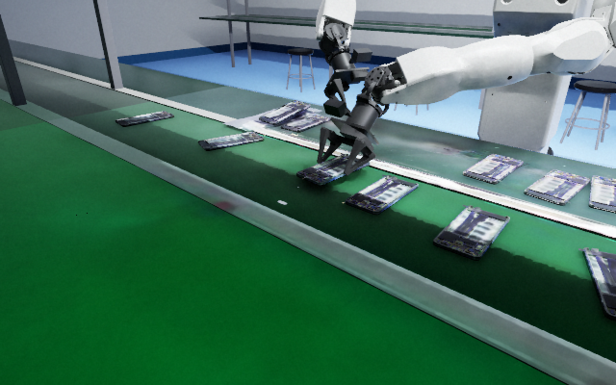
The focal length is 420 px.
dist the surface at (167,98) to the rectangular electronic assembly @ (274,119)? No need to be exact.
54 centimeters
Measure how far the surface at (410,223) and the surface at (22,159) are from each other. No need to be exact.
92 centimeters
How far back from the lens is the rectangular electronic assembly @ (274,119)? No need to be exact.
127 centimeters
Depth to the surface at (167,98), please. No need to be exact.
157 centimeters
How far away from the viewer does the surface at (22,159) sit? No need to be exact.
101 centimeters
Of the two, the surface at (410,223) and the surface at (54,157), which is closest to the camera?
the surface at (410,223)
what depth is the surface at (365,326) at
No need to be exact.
51 centimeters
